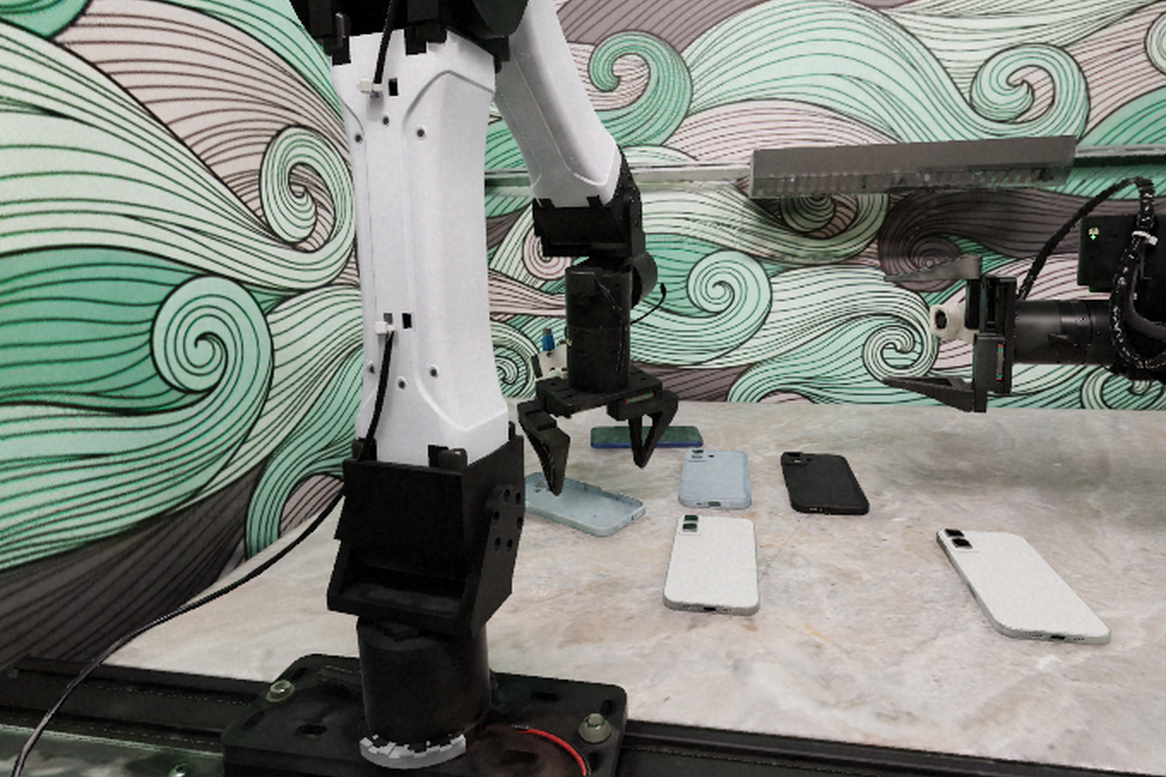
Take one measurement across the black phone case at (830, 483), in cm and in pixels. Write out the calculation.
Actual span ≈ 7.6 cm
Endpoints: (785, 483), (859, 483)
Span in the image = 859 − 785 = 74 px
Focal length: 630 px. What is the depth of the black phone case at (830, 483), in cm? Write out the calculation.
Distance = focal length × actual span / span in the image = 630 × 7.6 / 74 = 64.7 cm
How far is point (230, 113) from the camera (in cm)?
60.8
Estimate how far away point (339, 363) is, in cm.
77.7
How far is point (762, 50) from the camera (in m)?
0.98
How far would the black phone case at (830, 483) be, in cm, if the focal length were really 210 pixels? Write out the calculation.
Distance = focal length × actual span / span in the image = 210 × 7.6 / 74 = 21.6 cm
